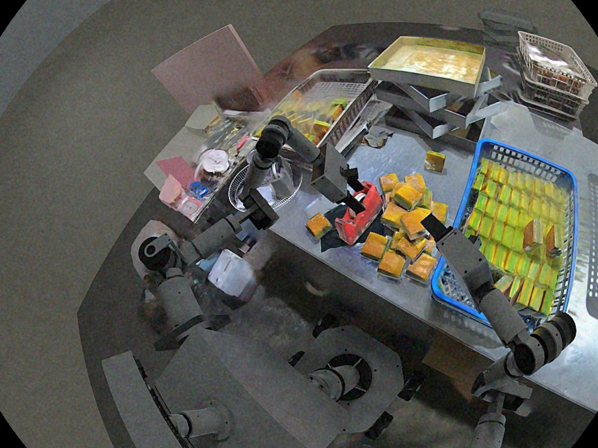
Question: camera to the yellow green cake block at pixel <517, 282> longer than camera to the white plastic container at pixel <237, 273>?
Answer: No

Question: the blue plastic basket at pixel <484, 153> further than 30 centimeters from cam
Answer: Yes

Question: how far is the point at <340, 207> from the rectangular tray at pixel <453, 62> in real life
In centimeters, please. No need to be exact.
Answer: ~87 centimeters

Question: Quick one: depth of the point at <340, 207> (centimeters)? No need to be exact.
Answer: ~94 centimeters

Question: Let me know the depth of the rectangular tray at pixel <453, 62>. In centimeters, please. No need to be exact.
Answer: ~77 centimeters

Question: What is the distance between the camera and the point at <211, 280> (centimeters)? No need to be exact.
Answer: ~168 centimeters

